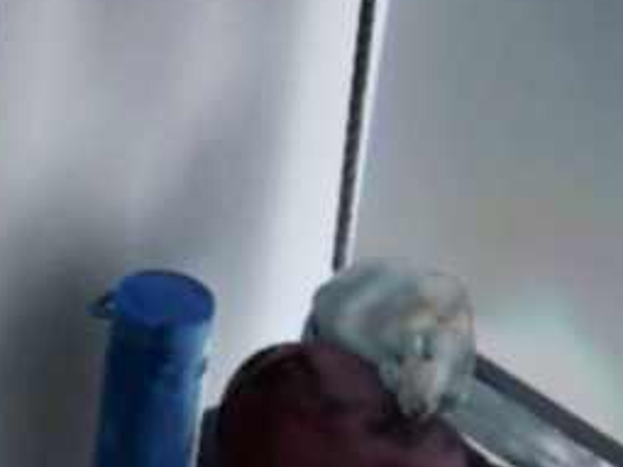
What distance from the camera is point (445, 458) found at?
3.50m

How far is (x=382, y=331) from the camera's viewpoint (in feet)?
11.45

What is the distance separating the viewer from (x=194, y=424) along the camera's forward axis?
347.3cm

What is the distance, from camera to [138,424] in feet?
11.33

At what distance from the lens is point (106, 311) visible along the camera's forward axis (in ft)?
11.31

